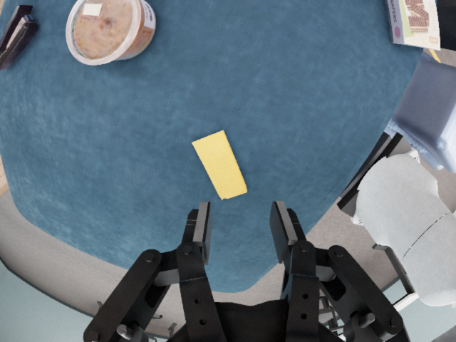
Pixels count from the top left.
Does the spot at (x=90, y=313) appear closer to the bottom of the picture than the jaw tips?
Yes.

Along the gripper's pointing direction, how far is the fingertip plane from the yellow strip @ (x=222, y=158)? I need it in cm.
14.1 centimeters.

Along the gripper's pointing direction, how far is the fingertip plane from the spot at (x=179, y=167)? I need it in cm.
14.3 centimeters.

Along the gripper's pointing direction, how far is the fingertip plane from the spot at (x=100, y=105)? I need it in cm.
13.6 centimeters.

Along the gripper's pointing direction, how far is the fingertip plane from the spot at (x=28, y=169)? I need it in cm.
13.5 centimeters.

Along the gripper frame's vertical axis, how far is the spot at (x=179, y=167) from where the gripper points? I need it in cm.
Down 4.0 centimeters.

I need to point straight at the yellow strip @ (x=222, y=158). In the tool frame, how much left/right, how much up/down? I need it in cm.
Left 1.7 centimeters, down 2.5 centimeters.

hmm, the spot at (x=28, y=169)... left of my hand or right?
Left.

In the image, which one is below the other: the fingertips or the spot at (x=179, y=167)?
The fingertips.

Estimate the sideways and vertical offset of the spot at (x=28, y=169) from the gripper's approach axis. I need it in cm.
Left 41.8 centimeters, down 3.7 centimeters.

